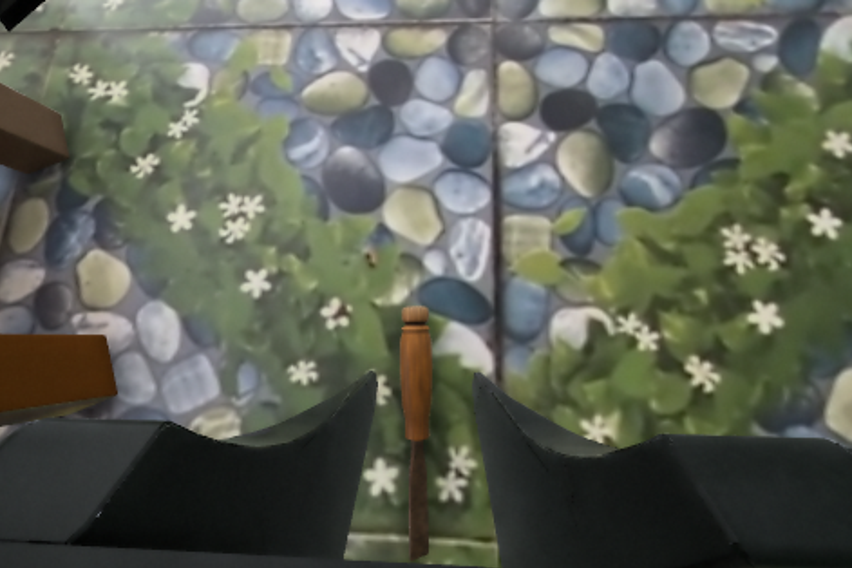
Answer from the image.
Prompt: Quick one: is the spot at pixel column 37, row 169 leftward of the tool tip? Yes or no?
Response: Yes.

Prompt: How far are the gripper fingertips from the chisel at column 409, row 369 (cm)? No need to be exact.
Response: 5cm.

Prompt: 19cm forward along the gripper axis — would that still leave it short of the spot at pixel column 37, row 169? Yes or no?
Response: No.

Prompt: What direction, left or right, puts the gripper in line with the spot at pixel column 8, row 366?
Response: Left.

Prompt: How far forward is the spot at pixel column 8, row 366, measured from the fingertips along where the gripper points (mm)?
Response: 6mm.

